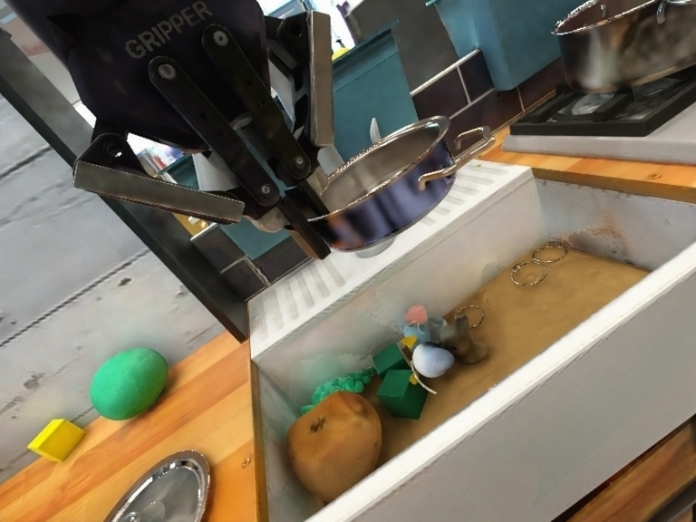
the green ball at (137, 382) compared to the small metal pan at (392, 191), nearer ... The small metal pan
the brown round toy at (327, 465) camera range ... 22.2cm
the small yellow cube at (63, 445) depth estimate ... 33.3cm
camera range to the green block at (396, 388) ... 28.5cm
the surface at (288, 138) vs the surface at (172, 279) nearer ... The surface at (288, 138)
